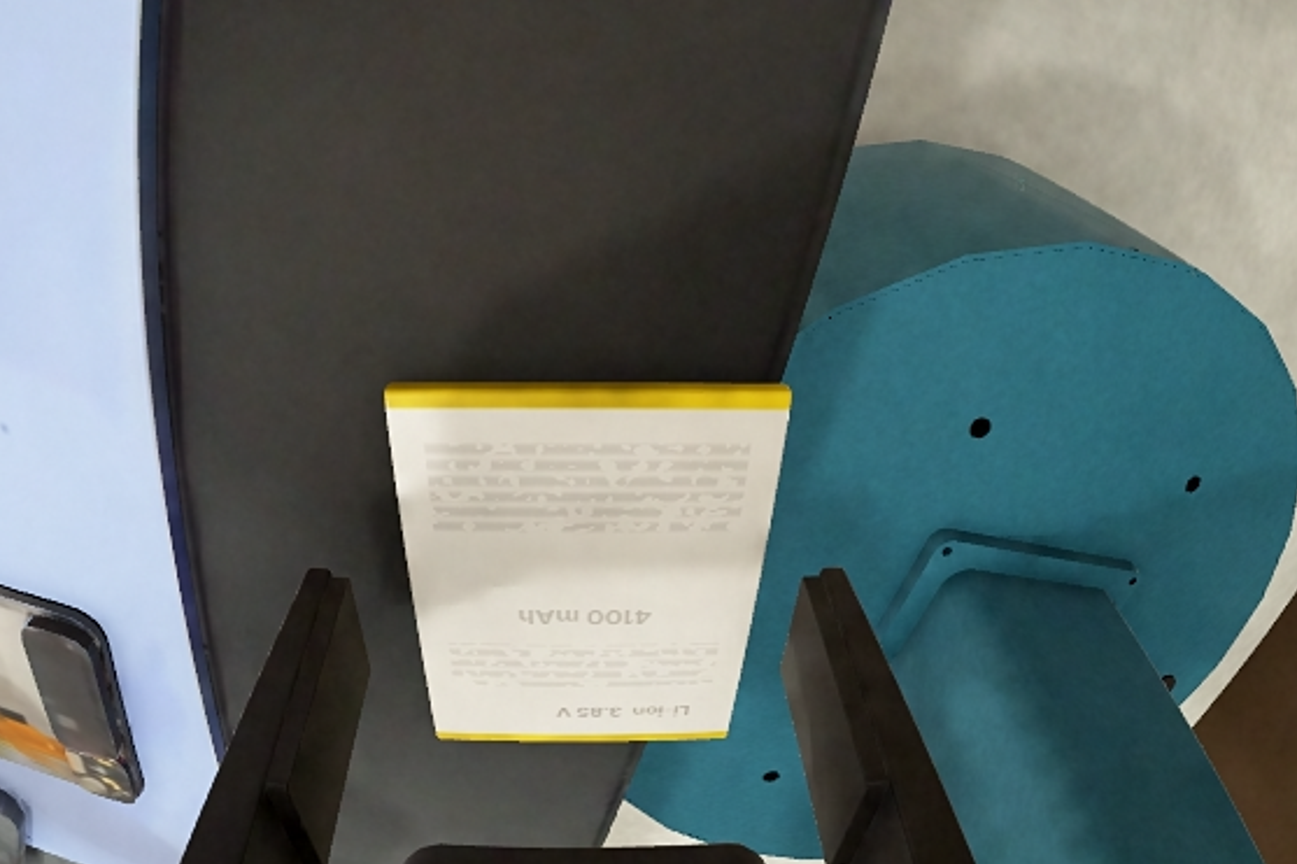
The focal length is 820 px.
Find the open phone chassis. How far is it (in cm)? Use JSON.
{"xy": [5, 697], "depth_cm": 15.5}
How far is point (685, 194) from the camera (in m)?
0.107
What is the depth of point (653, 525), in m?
0.132
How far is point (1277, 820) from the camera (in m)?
0.808
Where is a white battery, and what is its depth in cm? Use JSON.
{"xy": [573, 625], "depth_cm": 14.4}
